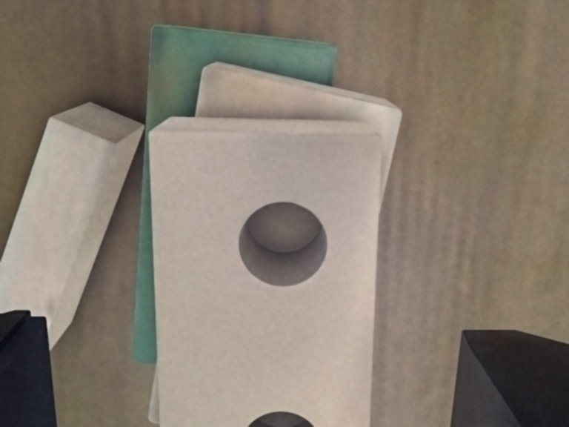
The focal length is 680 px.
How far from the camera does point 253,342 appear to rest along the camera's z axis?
92 mm

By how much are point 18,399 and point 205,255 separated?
28mm

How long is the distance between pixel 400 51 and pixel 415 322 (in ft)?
0.236

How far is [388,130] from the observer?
0.099m

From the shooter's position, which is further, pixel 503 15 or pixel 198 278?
pixel 503 15

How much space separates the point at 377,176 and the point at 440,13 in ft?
0.308

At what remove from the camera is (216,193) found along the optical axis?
0.087 m

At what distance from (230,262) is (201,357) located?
14 mm

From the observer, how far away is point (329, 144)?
8.5 centimetres

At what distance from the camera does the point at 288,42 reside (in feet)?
0.363

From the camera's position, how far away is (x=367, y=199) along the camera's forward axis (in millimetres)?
87

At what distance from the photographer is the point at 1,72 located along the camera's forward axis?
169mm

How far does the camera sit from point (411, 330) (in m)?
0.186

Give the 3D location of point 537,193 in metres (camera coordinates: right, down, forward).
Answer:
(0.066, -0.005, 0.176)

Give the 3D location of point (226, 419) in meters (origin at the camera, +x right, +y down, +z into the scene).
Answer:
(-0.008, 0.029, 0.095)

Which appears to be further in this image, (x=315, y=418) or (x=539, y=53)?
(x=539, y=53)

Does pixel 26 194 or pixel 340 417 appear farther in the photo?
pixel 26 194
